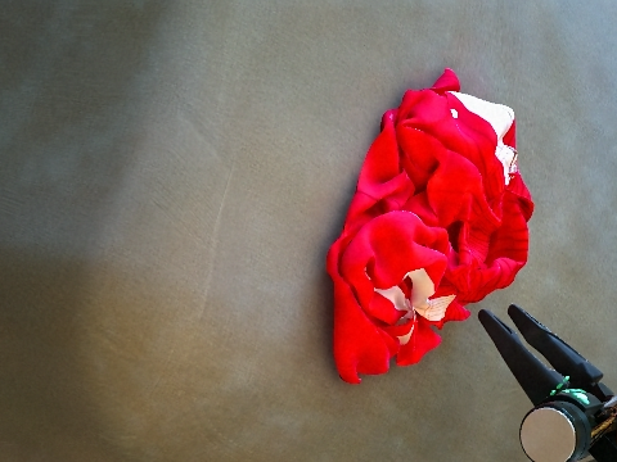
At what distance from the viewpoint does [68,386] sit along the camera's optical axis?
3.675 ft

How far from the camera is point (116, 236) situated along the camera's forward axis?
110.7cm

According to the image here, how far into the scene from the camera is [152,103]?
113.3 cm

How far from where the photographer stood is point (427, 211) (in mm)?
1241

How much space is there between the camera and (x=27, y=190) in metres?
1.14

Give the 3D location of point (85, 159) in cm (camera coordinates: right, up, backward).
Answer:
(-13.3, 4.3, -113.4)

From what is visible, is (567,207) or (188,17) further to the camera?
(567,207)

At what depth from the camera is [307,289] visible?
3.906 feet

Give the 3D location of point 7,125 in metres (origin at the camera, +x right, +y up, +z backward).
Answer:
(-0.186, 0.066, -1.173)

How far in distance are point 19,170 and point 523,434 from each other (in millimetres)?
359

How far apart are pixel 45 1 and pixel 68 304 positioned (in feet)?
0.69

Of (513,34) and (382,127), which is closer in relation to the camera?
(382,127)

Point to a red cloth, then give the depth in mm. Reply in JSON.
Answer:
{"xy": [414, 190], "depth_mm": 1242}

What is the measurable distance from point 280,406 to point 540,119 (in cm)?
35.6

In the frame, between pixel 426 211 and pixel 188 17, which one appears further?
pixel 426 211

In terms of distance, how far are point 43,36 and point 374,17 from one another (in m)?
0.21

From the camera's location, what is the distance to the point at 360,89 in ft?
4.00

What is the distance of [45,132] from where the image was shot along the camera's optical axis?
3.794 feet
